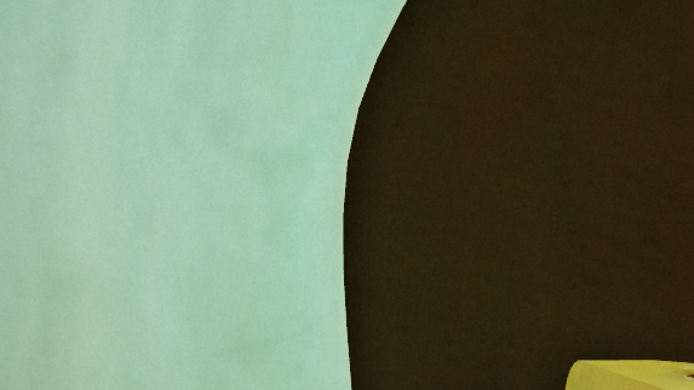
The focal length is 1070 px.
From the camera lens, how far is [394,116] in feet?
0.364

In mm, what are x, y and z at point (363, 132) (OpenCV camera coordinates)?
(2, -6, 111)

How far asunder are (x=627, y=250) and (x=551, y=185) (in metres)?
0.010

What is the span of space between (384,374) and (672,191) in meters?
0.035

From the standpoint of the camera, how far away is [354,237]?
111 mm

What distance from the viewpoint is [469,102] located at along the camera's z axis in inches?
4.36

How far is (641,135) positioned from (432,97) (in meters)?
0.022

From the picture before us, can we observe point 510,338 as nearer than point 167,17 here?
No

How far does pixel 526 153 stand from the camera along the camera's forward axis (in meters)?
0.111

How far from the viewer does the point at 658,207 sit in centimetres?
11.1

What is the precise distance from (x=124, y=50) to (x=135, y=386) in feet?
0.073

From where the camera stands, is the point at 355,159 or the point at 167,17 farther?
the point at 355,159

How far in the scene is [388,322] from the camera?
0.365 ft

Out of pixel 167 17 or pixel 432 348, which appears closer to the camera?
pixel 167 17

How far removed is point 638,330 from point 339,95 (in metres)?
0.052

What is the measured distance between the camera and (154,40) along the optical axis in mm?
66

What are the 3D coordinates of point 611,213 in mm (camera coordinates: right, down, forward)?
(27, 2, 111)

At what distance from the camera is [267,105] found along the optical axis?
0.071 meters

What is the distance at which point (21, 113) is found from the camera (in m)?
0.069

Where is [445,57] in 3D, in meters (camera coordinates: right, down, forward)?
(0.010, -0.014, 0.111)

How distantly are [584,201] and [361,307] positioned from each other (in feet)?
0.084
